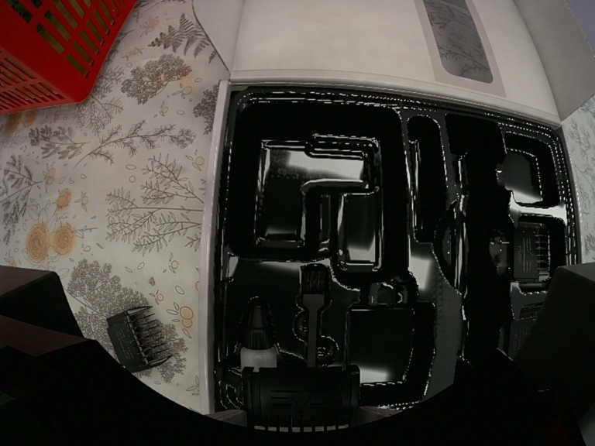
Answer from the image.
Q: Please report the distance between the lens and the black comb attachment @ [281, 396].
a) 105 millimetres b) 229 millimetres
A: a
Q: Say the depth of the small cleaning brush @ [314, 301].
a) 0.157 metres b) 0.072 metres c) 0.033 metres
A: a
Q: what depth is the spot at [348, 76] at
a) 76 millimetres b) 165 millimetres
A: b
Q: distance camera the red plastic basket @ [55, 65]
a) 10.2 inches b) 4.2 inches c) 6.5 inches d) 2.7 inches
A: c
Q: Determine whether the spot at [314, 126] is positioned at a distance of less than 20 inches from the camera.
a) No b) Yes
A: b
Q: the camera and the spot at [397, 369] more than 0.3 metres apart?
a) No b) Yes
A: a
